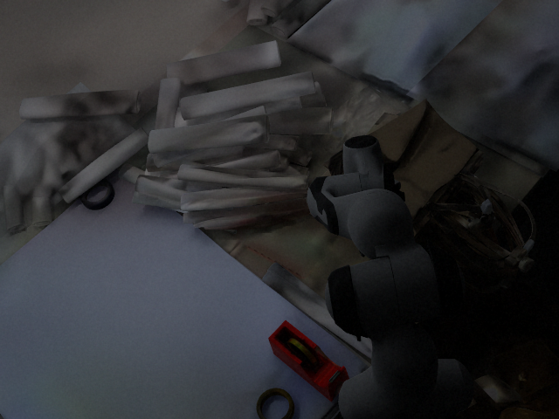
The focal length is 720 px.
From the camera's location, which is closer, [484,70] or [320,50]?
[484,70]

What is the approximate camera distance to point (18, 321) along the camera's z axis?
6.624 ft

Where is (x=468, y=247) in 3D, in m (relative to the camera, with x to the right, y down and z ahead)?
(0.466, 0.094, 1.771)

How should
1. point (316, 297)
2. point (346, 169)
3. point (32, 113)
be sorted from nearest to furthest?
point (346, 169) < point (316, 297) < point (32, 113)

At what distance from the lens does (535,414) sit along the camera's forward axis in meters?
1.872

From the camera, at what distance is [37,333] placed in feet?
6.522

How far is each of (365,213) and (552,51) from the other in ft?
4.333

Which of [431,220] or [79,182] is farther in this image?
[79,182]

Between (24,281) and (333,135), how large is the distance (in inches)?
39.71

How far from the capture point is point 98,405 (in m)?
1.836

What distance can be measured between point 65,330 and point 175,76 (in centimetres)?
85.7

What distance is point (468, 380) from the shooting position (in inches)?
52.56

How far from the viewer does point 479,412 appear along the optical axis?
198.0 cm

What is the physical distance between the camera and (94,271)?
2.068m

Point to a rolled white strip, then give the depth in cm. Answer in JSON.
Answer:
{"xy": [264, 90], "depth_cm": 211.6}

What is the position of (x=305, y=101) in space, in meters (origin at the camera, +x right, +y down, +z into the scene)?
(0.080, -0.334, 2.227)

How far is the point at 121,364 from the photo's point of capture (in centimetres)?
188.9

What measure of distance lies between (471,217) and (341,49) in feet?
2.828
